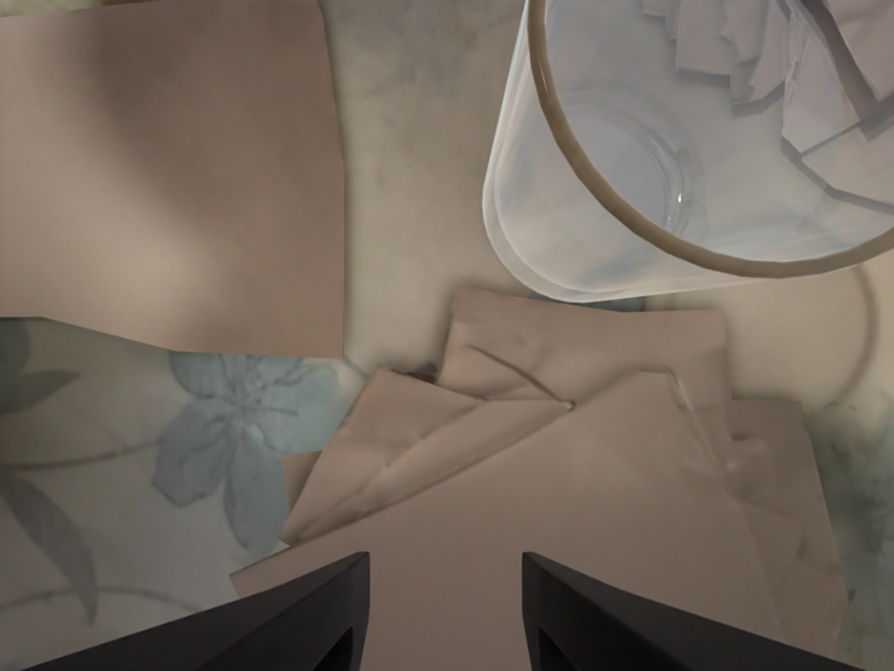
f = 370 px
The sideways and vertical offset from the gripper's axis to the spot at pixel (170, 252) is 11 cm left and 9 cm up.
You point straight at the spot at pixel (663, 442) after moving 9 cm right and 1 cm up.
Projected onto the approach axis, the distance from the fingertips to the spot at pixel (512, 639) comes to 7 cm.
